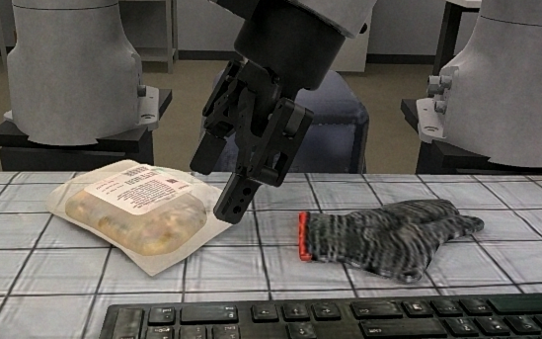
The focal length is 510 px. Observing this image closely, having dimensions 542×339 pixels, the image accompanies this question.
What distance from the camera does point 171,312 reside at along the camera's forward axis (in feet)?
0.995

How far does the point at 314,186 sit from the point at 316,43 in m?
0.173

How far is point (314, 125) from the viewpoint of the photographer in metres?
0.650

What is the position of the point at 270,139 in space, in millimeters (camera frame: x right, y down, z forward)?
(-1, -20, 345)

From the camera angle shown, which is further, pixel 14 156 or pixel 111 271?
pixel 14 156

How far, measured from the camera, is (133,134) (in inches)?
22.35

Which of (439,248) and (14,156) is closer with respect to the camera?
(439,248)

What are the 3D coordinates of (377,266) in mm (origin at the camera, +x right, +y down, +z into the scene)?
(77, 70, 374)

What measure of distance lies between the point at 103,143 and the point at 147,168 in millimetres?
143

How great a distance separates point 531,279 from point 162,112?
0.470 metres

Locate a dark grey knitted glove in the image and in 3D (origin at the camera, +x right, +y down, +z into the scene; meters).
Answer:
[401,233], at (0.103, 0.051, 0.413)

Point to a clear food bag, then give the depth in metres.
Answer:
(162, 208), 0.380 metres

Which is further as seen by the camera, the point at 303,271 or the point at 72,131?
the point at 72,131

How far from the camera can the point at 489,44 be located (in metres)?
0.546

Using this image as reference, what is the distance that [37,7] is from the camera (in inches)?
19.63

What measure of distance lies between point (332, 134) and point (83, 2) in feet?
1.082

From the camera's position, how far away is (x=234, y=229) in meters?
0.422

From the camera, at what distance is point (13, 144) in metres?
0.555

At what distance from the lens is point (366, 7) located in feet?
1.213
